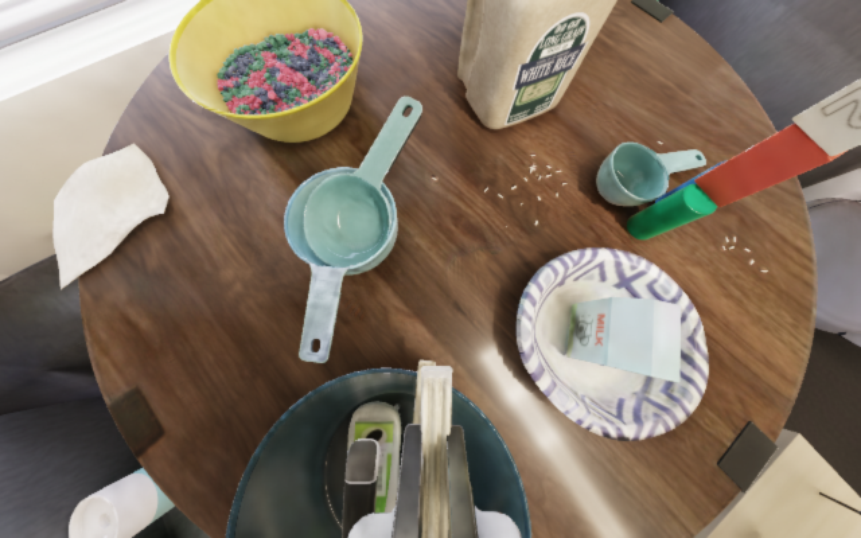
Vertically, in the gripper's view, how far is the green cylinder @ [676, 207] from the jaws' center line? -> 8.2 cm up
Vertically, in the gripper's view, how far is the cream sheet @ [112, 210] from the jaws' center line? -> 7.6 cm up
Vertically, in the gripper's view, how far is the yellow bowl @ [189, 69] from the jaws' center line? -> 20.5 cm up
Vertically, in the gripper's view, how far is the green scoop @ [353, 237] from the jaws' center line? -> 5.1 cm up
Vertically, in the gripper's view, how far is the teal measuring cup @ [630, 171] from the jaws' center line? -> 11.5 cm up
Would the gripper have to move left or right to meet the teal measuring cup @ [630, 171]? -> right
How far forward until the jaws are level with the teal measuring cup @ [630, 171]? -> around 21.5 cm
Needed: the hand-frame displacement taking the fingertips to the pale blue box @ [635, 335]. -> 13.9 cm right, 0.1 cm up, 7.6 cm forward
